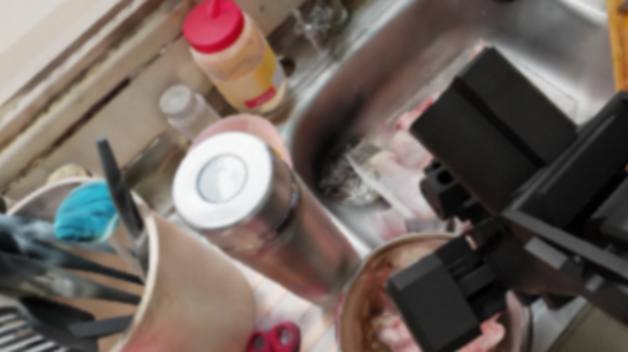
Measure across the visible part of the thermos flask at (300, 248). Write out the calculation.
True span ≈ 7.1 cm
Endpoints: (274, 281), (328, 214)
Apparent span = √((328 − 274)² + (281 − 214)²) = 86 px
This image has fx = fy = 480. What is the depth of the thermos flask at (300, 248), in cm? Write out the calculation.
Depth = focal length × true span ÷ apparent span = 480 × 7.1 ÷ 86 = 39.6 cm
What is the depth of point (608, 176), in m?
0.190
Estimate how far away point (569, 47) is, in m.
0.681
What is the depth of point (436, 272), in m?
0.306
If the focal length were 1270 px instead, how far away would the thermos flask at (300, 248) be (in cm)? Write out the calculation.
Depth = focal length × true span ÷ apparent span = 1270 × 7.1 ÷ 86 = 104.8 cm
